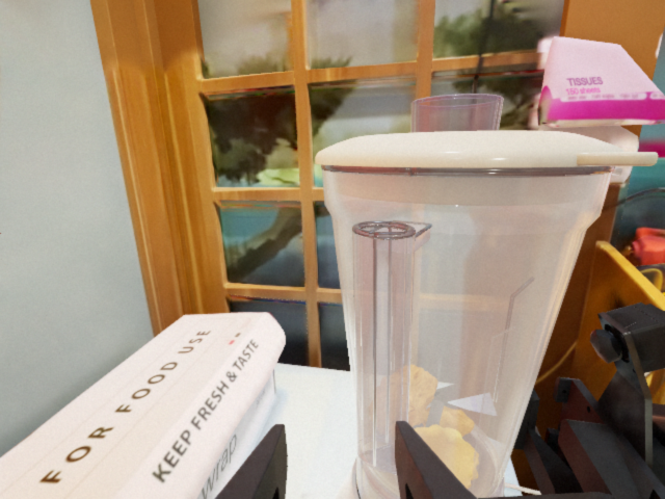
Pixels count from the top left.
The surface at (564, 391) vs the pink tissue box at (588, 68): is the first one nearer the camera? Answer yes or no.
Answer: Yes
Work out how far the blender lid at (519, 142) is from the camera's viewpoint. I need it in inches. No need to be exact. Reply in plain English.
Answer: It's roughly 5 inches from the lens.
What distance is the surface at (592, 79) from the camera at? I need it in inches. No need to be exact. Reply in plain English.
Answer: Roughly 16 inches.
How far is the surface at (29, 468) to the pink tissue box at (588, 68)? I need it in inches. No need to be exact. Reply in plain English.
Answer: Close to 26 inches.
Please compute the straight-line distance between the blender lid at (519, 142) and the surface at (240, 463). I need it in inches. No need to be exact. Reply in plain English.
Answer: I'd say 18 inches.
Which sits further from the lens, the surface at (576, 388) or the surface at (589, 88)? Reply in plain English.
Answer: I'd go with the surface at (589, 88).
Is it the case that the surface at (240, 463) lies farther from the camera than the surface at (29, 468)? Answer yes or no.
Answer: Yes
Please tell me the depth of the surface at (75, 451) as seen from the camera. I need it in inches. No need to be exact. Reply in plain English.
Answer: Somewhere near 11 inches.
